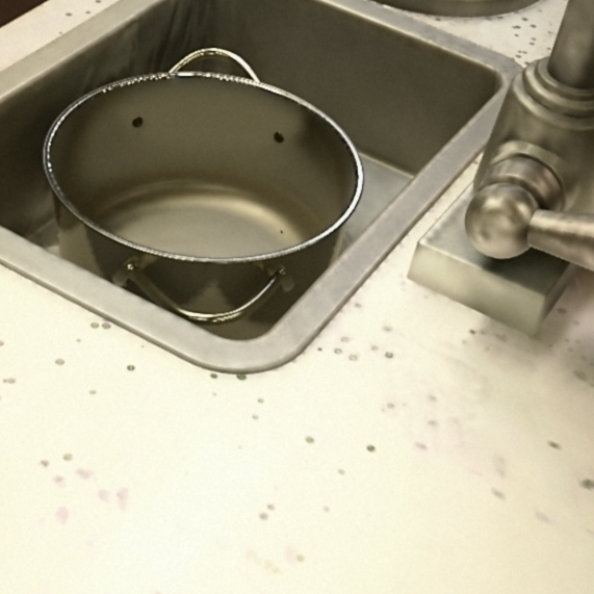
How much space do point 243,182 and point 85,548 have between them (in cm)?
26.3

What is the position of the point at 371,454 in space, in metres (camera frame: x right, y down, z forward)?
(0.023, 0.049, 0.389)

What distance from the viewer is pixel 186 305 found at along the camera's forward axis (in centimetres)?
47.5

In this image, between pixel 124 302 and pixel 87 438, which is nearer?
pixel 87 438

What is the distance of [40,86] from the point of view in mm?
522

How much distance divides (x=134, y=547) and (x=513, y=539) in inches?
4.40

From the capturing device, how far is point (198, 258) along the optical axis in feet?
1.495

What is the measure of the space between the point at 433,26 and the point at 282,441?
0.920 ft

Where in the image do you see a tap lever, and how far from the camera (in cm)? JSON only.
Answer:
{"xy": [501, 229], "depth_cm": 40.6}

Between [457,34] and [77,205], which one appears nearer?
[77,205]

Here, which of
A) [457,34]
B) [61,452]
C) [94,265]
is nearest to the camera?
[61,452]

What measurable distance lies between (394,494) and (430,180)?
162mm

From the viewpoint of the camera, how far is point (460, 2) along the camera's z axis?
60.2cm

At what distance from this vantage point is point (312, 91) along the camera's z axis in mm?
624

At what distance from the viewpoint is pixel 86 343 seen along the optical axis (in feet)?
1.346

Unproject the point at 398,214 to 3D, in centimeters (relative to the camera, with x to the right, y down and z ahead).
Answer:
(3.9, -3.2, 47.8)

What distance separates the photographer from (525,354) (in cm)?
43.2

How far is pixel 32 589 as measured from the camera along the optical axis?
1.111ft
